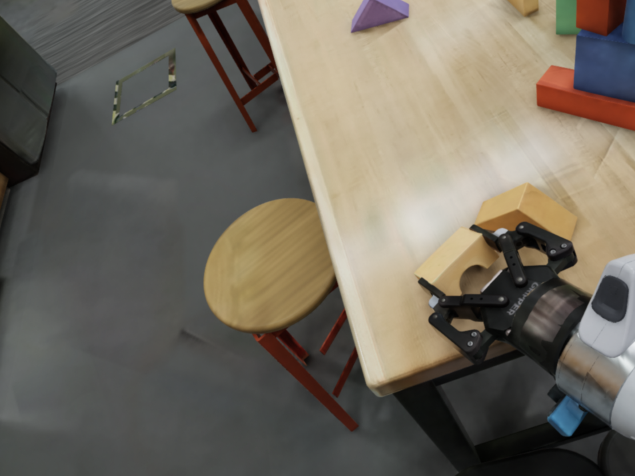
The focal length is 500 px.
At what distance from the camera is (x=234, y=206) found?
2.182 m

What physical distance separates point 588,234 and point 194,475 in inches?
57.73

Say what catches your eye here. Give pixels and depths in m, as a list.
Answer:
- blue block [618,78]: 0.542 m
- wooden arch block [449,274]: 0.515 m
- purple triangle block [385,12]: 0.847 m

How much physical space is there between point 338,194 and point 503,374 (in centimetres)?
97.4

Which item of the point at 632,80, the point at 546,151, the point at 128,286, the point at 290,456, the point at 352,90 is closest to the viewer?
the point at 632,80

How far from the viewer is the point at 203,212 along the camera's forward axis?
7.352ft

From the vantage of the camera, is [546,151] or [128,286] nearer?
[546,151]

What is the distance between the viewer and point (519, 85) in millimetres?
678

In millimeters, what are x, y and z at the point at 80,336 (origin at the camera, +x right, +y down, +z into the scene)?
(-1013, 420, 2124)

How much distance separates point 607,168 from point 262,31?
1.725 m

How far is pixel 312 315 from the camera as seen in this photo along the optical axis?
5.695 ft

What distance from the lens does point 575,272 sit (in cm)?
51.4

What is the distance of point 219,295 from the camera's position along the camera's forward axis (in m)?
1.074

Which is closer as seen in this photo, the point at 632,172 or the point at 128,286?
the point at 632,172

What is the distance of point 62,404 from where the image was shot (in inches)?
77.16

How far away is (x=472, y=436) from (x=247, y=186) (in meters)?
1.379

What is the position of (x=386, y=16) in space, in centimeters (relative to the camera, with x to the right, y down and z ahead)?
(11.8, -38.1, 85.3)

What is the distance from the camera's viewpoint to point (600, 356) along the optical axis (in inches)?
13.98
